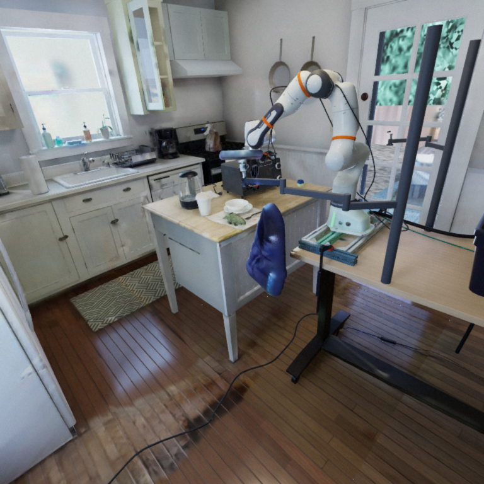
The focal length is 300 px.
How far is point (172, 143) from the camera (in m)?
3.22
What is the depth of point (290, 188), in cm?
109.1
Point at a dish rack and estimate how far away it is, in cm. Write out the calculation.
Pixel: (137, 159)
Edges: (116, 161), (156, 152)
Span in pixels = √((156 − 116)² + (161 − 152)²) = 41 px
True span ≈ 40.9 cm
Distance = focal length × true span / span in pixels = 300 × 40.9 / 41 = 299.3 cm
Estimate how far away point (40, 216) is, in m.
2.34
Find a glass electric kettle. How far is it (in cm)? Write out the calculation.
Pixel: (188, 199)
Edges: (190, 170), (190, 207)
Span in pixels = 207 − 170 = 37 px
True span ≈ 22.4 cm
Distance = focal length × true span / span in pixels = 300 × 22.4 / 37 = 181.6 cm
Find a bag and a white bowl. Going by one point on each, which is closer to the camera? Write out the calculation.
Bag: at (214, 146), depth ≈ 329.7 cm
White bowl: at (234, 203), depth ≈ 179.8 cm
Depths: 179.8 < 329.7
Closer: white bowl
